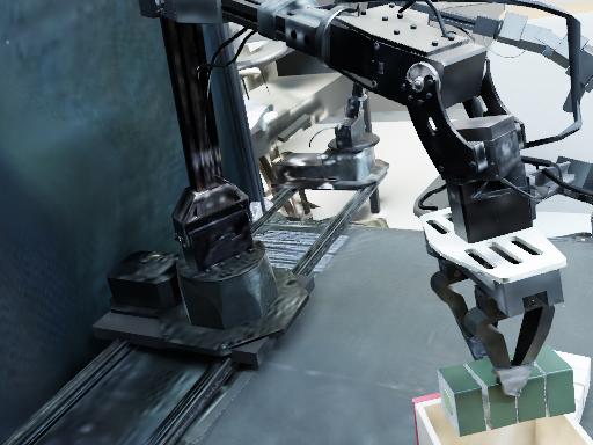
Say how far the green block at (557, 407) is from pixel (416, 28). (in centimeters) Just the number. 29.2
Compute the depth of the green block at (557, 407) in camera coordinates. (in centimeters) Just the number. 42.2
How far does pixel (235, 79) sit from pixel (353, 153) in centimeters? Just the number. 29.3
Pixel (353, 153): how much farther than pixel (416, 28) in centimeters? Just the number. 77.2
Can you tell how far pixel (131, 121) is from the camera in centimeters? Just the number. 86.7
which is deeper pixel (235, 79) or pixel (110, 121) pixel (235, 79)
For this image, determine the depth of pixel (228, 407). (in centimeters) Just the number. 67.0
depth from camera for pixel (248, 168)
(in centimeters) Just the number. 108.5
